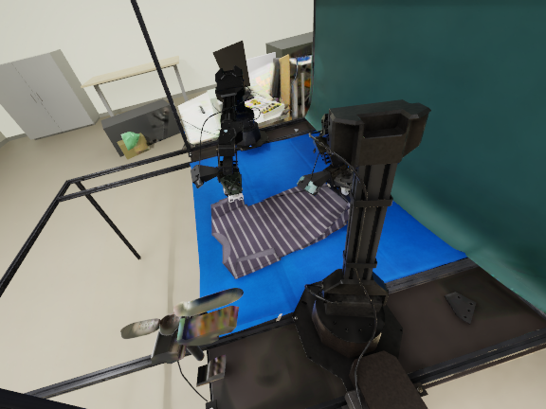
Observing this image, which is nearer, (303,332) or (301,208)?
(303,332)

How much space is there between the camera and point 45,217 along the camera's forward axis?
0.905 meters

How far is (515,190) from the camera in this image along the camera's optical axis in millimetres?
550

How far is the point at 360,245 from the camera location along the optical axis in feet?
1.168

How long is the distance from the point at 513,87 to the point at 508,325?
0.469 metres

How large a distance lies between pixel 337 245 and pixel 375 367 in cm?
32.7

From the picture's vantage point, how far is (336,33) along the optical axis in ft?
3.106

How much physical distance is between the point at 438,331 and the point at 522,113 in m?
0.455

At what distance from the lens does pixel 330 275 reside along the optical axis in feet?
1.403

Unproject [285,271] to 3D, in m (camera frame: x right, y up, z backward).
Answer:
(0.028, -0.188, -0.661)

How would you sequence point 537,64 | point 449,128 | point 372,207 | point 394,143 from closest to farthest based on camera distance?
point 394,143, point 372,207, point 537,64, point 449,128

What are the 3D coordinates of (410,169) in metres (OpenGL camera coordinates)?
(0.418, 0.107, -0.791)

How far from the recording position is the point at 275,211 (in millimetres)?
832

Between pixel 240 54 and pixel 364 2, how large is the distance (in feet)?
3.634

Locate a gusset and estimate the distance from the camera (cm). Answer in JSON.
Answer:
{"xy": [463, 306], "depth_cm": 57.0}

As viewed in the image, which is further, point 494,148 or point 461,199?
point 461,199

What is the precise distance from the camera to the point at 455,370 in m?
0.472

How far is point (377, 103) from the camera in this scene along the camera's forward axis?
316mm
